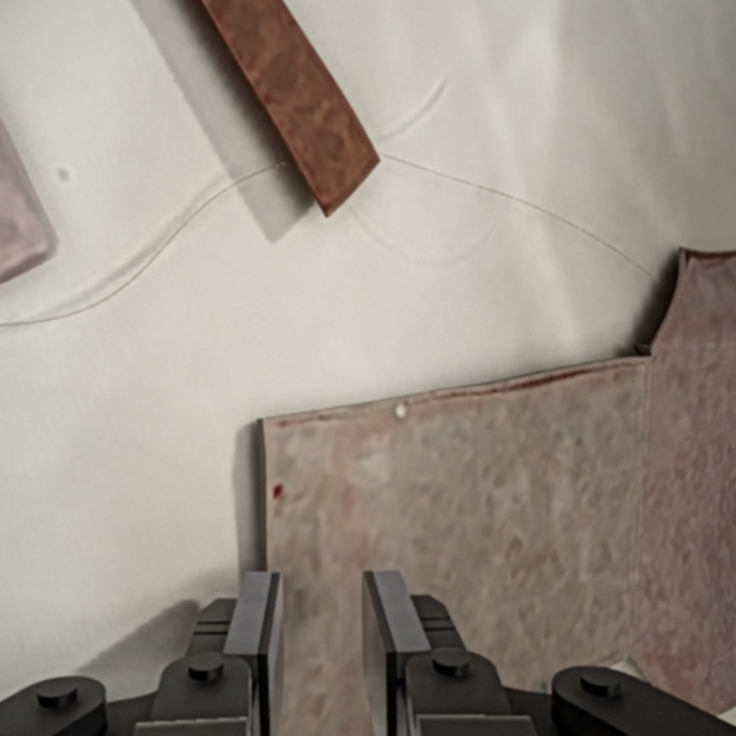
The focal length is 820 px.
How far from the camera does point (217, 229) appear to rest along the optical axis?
15.1cm

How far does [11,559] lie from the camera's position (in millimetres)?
131

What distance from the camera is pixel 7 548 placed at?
0.429ft

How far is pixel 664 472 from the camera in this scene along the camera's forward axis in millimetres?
242

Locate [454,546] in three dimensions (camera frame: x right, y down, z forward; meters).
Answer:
(0.020, 0.042, 0.193)

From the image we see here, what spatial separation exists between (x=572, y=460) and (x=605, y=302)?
0.04 metres

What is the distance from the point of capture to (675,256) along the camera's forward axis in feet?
0.81

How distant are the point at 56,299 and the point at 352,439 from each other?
6.7 centimetres

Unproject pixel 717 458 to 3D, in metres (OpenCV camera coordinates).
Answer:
(0.107, 0.028, 0.260)

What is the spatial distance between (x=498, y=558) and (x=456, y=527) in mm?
17

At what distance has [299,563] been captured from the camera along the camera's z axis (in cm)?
16.4

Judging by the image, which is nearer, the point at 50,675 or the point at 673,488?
the point at 50,675

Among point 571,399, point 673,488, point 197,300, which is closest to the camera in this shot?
point 197,300

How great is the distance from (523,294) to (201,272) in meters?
0.09

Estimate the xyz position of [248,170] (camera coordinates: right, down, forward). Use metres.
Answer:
(-0.023, -0.037, 0.154)

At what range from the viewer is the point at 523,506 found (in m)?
0.21

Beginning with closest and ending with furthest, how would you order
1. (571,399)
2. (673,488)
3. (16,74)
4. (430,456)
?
1. (16,74)
2. (430,456)
3. (571,399)
4. (673,488)

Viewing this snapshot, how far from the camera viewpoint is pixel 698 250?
0.25 metres

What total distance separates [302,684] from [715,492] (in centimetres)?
15.7

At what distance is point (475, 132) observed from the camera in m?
0.19

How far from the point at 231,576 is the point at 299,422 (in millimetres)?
33

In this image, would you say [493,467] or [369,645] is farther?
[493,467]
